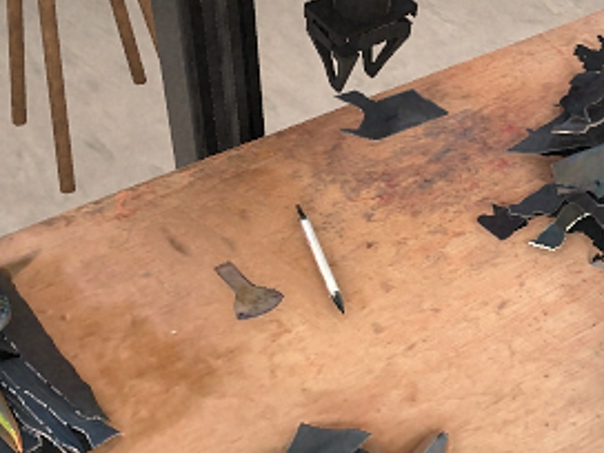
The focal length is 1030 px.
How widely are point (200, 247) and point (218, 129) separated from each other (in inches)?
16.68

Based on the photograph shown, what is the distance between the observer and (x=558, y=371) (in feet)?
2.675

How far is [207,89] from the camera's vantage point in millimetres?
1279

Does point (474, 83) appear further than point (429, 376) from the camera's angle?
Yes

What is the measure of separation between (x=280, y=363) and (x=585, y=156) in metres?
0.354

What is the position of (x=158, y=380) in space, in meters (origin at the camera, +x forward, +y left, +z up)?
(0.829, 0.113, -0.122)

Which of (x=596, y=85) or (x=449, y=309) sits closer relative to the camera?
(x=449, y=309)

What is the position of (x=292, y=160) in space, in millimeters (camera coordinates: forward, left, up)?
(1039, 10, 66)

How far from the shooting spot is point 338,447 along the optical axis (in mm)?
752

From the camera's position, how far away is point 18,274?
0.931 m

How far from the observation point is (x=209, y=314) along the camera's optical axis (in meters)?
0.882

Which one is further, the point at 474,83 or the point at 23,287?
the point at 474,83

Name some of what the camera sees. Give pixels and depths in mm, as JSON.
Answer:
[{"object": "dark pronged flat scrap", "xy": [409, 109], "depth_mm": 1095}]

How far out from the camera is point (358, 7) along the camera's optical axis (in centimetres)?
100.0

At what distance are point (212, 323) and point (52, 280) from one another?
6.16 inches

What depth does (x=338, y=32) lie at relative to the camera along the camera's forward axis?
3.273ft

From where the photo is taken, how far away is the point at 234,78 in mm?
1309

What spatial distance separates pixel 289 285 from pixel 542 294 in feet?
0.717
